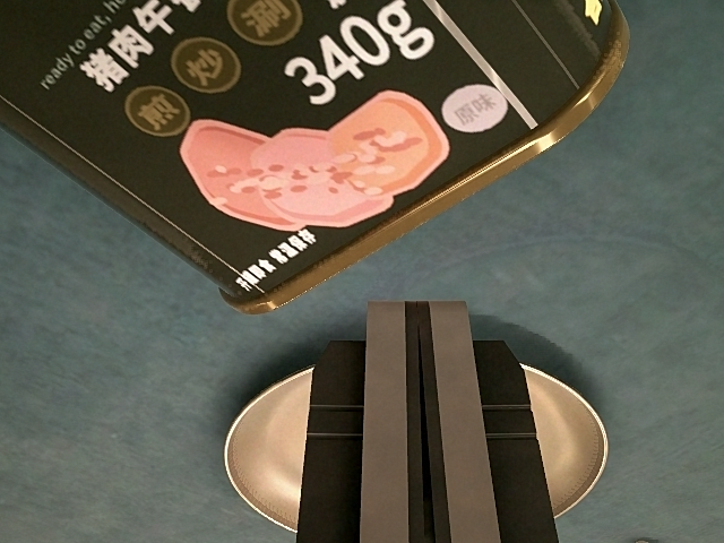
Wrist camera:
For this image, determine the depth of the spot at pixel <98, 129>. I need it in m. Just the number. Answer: 0.117
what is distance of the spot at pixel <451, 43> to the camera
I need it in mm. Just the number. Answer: 105
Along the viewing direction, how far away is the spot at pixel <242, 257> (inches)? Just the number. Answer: 5.4
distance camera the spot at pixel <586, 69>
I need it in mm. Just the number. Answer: 113
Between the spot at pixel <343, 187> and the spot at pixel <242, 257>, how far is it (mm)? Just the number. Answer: 26
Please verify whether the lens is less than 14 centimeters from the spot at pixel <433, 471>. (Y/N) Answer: Y.
